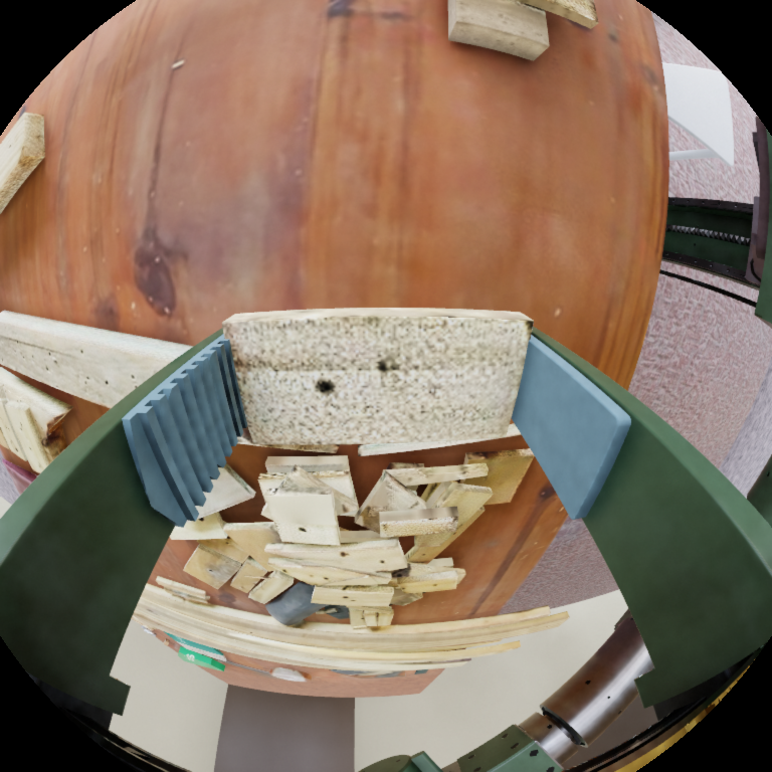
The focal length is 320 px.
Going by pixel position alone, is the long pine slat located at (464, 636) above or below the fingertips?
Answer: below
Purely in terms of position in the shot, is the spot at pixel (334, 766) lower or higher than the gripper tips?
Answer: lower
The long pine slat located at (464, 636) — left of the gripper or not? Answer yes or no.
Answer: no
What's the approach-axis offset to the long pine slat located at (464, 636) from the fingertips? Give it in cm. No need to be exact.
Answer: 6 cm
